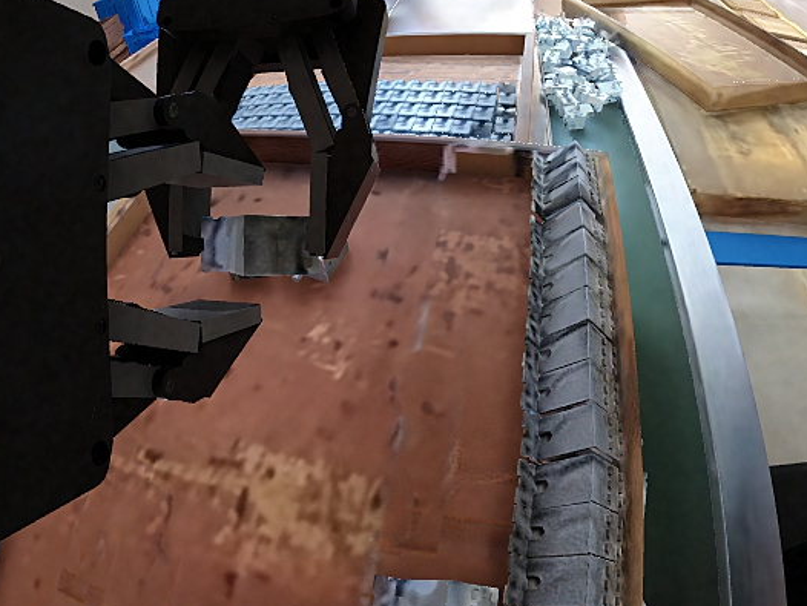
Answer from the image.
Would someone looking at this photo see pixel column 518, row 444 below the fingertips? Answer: Yes.
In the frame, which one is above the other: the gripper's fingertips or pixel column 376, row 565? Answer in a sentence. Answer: The gripper's fingertips appear above pixel column 376, row 565 in the frame.
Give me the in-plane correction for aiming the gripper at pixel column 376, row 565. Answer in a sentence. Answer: The offset is 3.7 centimetres right and 15.3 centimetres down.
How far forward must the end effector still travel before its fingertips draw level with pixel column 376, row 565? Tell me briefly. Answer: About 4.2 centimetres.
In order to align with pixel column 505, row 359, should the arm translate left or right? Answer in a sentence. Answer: For pixel column 505, row 359, it's right.
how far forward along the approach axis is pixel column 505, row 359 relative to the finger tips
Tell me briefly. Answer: About 13.4 centimetres, forward only.
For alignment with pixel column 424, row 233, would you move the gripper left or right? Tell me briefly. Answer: Right.
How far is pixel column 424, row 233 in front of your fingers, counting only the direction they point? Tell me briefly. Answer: 20.5 centimetres ahead.
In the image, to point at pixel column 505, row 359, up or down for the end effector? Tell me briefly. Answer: Down, in its own frame.
